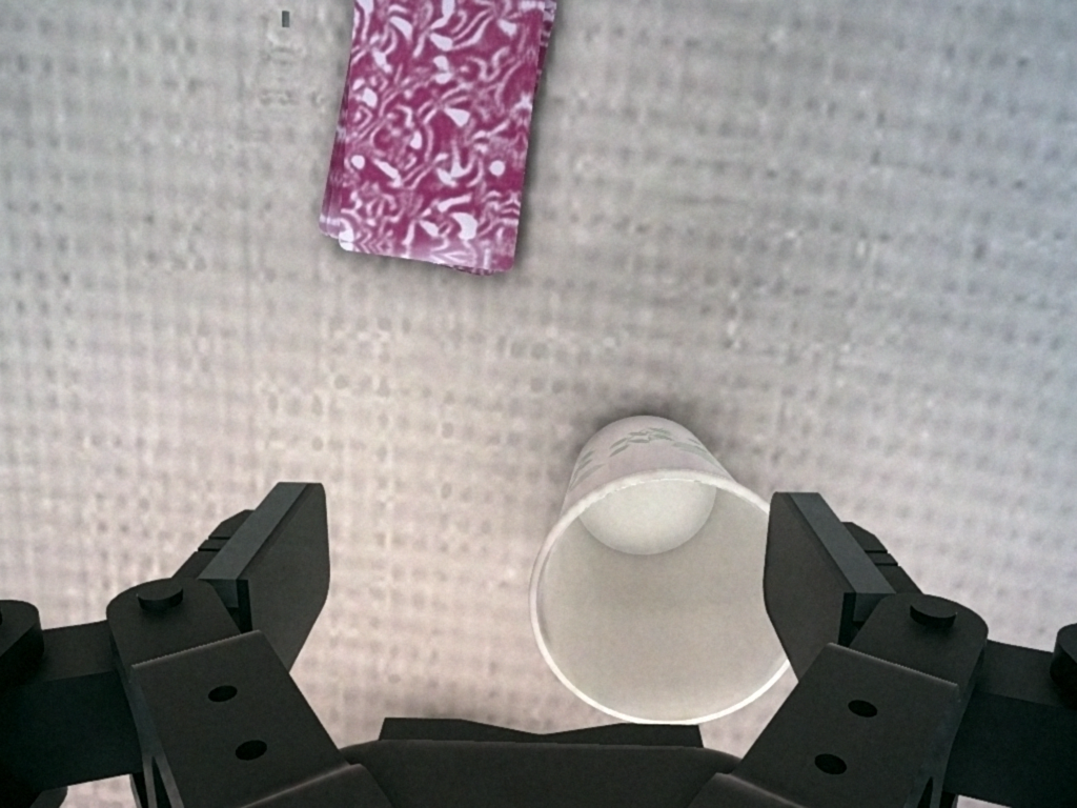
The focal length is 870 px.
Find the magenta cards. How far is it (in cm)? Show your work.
Location: (437, 56)
Opposite edges: (347, 123), (528, 136)
Size in pixels = √((528 - 347)² + (136 - 123)²) = 181 px
Real size ≈ 5.7 cm
Distance = focal length · real size / size in pixels = 870 · 5.7 / 181 = 27.4 cm
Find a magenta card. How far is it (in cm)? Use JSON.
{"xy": [336, 202], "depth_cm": 28.1}
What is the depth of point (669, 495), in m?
0.30
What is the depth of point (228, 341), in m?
0.30
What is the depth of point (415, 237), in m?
0.28
